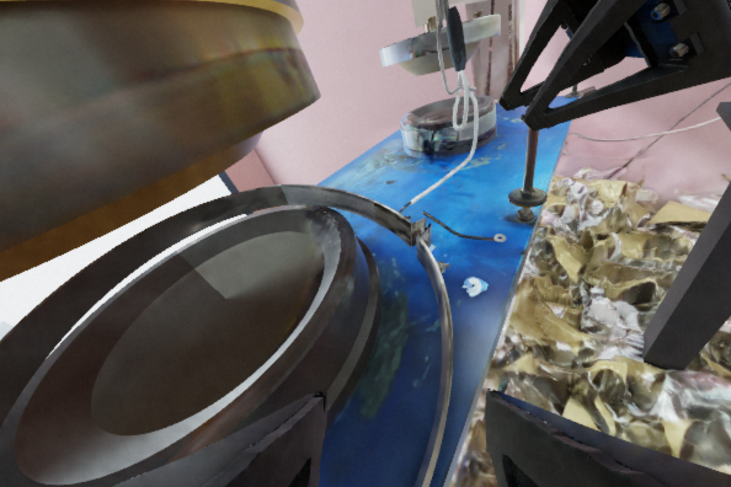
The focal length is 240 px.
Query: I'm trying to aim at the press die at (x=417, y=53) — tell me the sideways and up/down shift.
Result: right: 3.7cm; up: 31.7cm
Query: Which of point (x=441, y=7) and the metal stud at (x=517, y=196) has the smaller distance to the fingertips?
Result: the metal stud at (x=517, y=196)
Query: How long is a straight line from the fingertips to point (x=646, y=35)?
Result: 19.3cm
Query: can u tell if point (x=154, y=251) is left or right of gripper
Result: left
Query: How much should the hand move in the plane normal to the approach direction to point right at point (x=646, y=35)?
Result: right: 12.0cm; up: 14.4cm
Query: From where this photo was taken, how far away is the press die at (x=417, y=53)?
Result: 37.8cm
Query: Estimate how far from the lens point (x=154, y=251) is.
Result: 24.5cm
